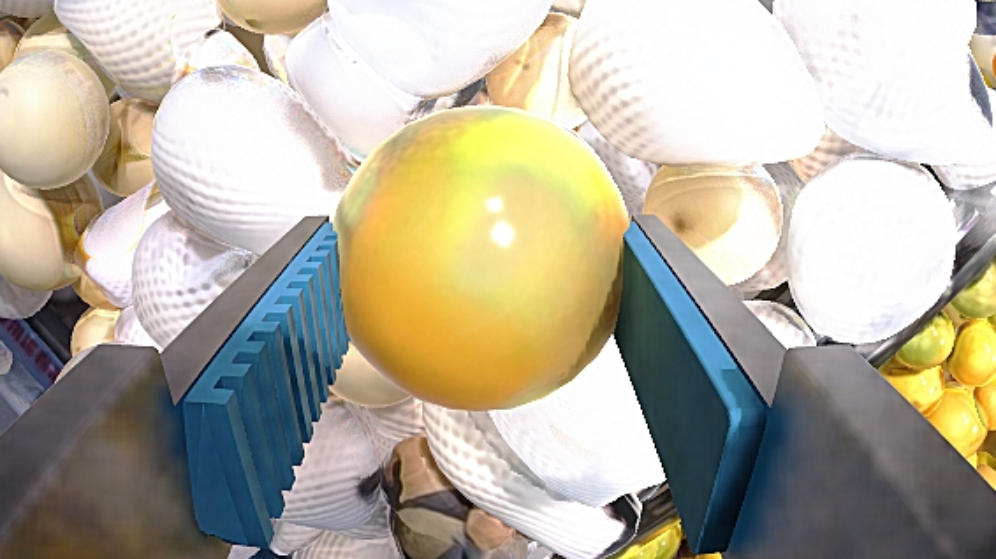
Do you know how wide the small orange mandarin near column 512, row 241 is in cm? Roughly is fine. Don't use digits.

four centimetres

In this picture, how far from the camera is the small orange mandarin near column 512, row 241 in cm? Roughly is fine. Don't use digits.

seven centimetres

